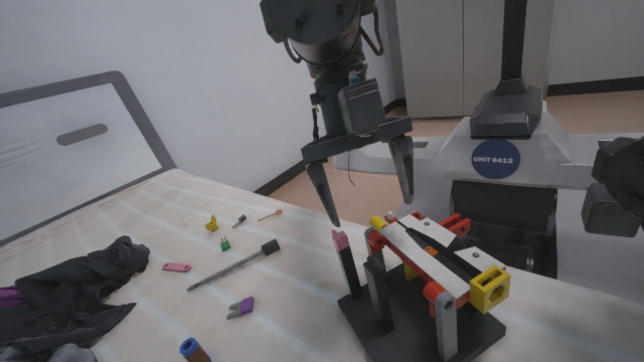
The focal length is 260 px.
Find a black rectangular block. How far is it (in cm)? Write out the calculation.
Pixel: (273, 245)
Edges: (186, 289), (278, 243)
Size in pixels = √((278 - 186)² + (289 - 243)²) = 103 px
True size ≈ 18.8 cm
Distance = focal length · true size / size in pixels = 260 · 18.8 / 103 = 47.5 cm
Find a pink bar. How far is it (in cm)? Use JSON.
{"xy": [176, 266], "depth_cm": 54.3}
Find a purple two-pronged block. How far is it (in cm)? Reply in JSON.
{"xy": [247, 303], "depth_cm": 40.9}
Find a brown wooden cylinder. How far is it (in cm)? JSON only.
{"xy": [192, 348], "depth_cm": 32.0}
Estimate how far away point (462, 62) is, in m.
1.794
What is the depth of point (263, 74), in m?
1.579
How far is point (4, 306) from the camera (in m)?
0.503
